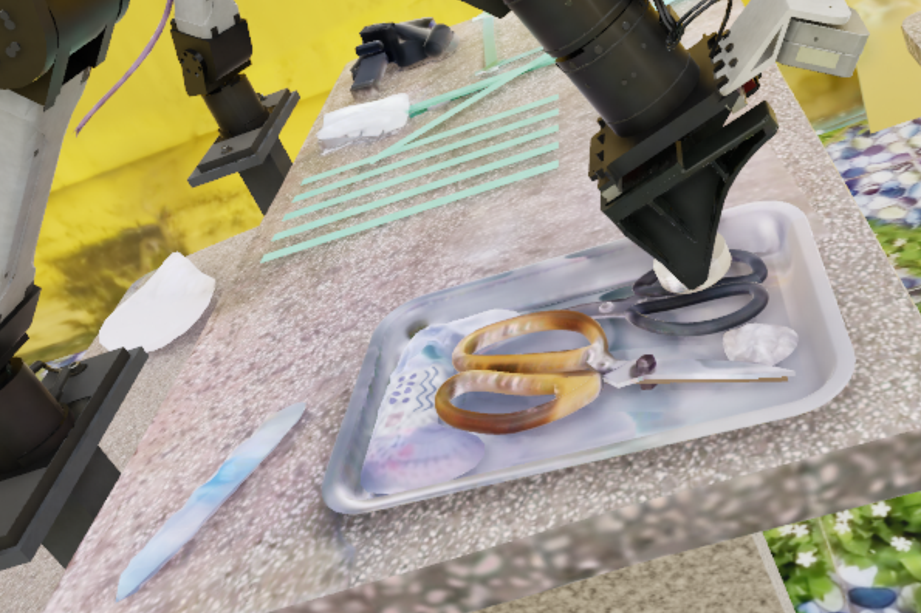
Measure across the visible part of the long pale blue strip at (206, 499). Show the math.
Actual span ~ 15.8 cm
Edges: (116, 597), (297, 402)
Apparent span = sqrt((297 - 116)**2 + (597 - 402)**2) = 266 px
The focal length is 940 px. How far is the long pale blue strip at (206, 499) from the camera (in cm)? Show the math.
Distance = focal length * actual span / apparent span = 940 * 15.8 / 266 = 55.8 cm
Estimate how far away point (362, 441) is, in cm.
56.8
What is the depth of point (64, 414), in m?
0.70
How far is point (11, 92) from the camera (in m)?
0.51
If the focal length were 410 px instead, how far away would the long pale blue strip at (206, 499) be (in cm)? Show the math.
Distance = focal length * actual span / apparent span = 410 * 15.8 / 266 = 24.4 cm
